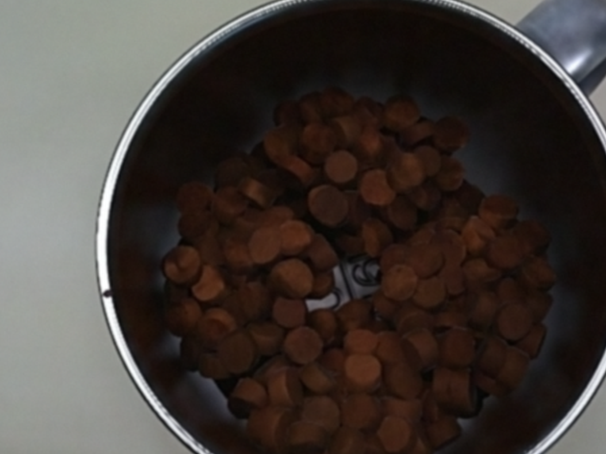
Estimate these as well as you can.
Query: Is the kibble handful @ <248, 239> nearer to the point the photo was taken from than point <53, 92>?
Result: yes
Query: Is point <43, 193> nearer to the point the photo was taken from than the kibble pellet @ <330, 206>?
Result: no
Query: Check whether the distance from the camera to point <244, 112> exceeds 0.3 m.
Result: no
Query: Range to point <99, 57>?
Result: 23.7 cm
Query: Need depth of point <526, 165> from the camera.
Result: 18.4 cm
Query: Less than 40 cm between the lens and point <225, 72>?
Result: yes
